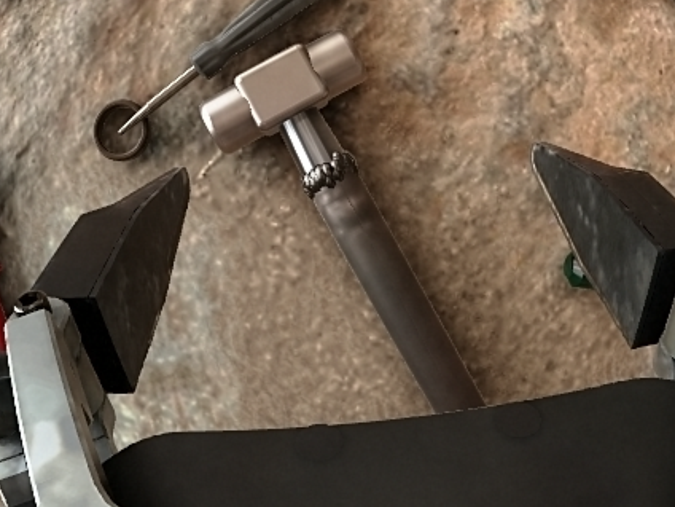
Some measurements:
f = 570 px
* **sideways offset of the hammer at x=328, y=72 from fingertips (centimetres):** 0.7 to the left
* **Euclidean distance to the spot at pixel x=323, y=137 from fingertips (centimetres):** 12.5
* **TCP to the hammer at x=328, y=72 along tool axis (centimetres):** 12.7
